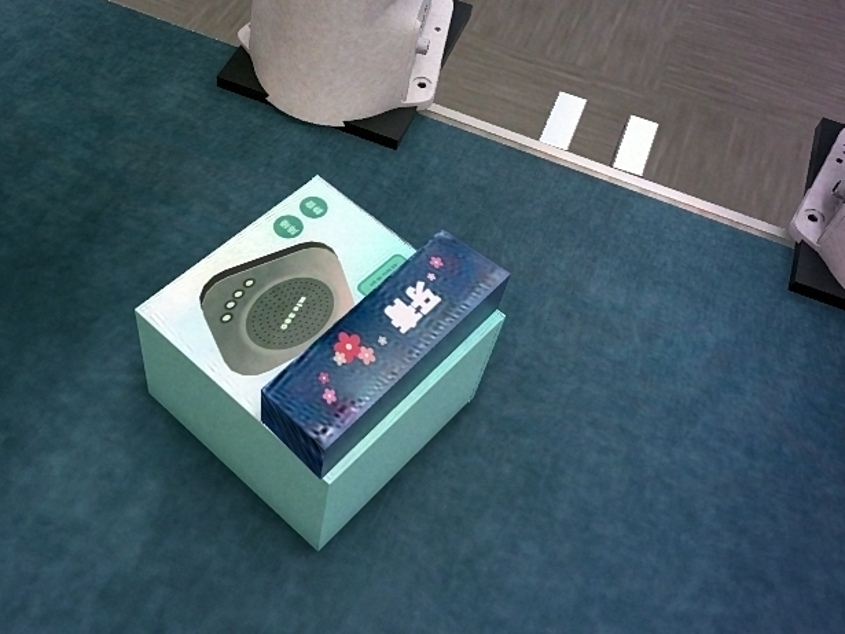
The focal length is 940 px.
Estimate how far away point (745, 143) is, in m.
1.903
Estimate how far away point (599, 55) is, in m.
2.034
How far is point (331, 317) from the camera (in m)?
0.569
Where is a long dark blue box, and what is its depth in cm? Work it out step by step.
Location: (389, 319)
Endpoints: (282, 442), (478, 253)
Size in the image = √((478 − 282)² + (442 − 253)²) = 272 px
Real size ≈ 16.3 cm
Depth = focal length × real size ÷ size in the image = 940 × 16.3 ÷ 272 = 56.3 cm
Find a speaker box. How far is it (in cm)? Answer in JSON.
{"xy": [278, 274], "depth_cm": 58.5}
